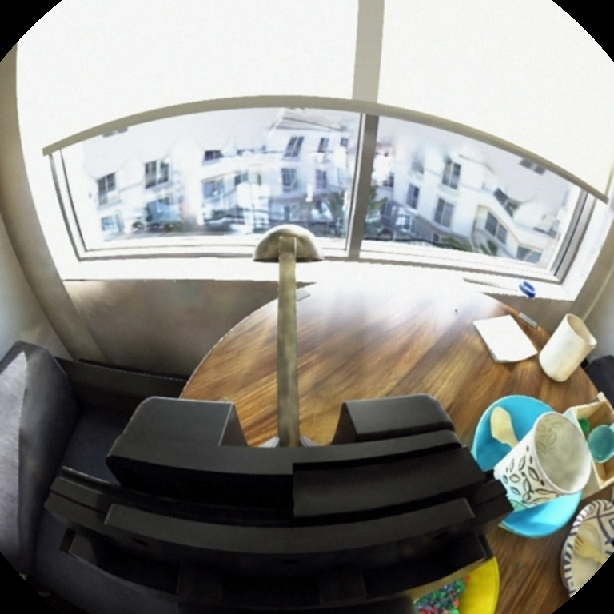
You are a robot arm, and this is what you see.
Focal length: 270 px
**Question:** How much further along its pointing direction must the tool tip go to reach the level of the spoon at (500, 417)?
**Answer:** 0.055 m

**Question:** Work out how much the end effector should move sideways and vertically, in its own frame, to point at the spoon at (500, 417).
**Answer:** right: 0.241 m, down: 0.083 m

